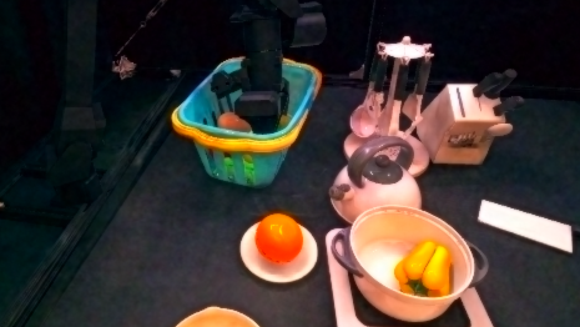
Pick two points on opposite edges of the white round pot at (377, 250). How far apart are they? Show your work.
Real span ≈ 12.2 cm
Opposite edges: (370, 209), (448, 305)
Span in the image = sqrt((448 - 370)^2 + (305 - 209)^2) = 124 px
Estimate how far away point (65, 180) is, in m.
0.54
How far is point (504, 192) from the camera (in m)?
0.59
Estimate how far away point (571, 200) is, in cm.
57.1
